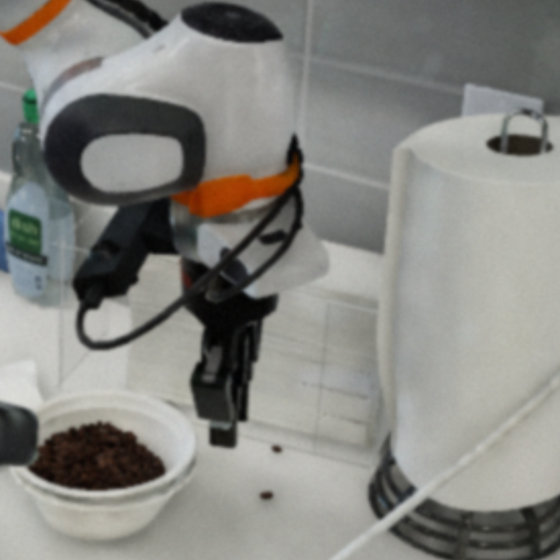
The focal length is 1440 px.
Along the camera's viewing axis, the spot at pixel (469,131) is 110.6 cm out.
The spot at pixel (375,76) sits 125.6 cm from the camera.
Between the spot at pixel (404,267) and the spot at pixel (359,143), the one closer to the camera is the spot at pixel (404,267).
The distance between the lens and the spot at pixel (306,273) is 100.6 cm.
